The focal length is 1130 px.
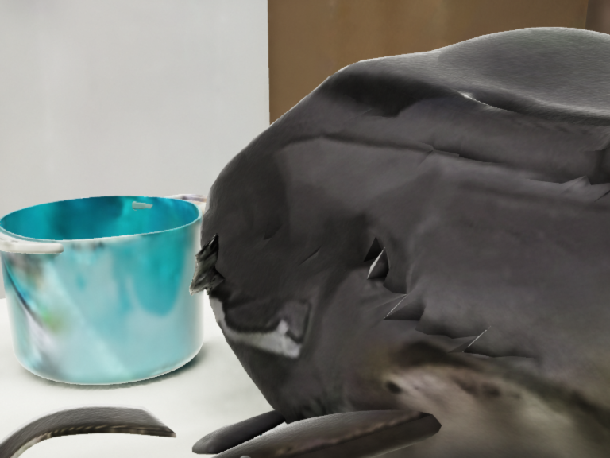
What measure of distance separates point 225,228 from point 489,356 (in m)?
0.203

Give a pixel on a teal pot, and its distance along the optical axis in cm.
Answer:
[63, 284], 58.1 cm

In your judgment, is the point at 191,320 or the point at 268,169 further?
the point at 191,320

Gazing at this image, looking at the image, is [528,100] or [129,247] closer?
[528,100]

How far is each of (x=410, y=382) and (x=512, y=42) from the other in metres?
0.200

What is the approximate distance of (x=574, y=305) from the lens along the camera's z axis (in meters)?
0.373

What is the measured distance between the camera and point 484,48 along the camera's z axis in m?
0.537

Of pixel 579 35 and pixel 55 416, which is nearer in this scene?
pixel 55 416

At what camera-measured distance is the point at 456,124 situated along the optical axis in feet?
1.498

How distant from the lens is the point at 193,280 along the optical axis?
0.519 metres

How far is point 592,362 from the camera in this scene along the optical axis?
0.364 m

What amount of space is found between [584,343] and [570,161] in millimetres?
70

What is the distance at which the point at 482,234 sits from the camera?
417 millimetres

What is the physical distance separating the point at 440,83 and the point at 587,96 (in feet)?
0.204

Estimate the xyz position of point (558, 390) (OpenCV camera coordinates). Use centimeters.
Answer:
(8.6, 5.5, 38.1)

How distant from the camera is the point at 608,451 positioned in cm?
37.8

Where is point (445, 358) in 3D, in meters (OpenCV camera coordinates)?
(0.051, 0.047, 0.411)

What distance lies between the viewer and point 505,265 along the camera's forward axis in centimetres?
40.2
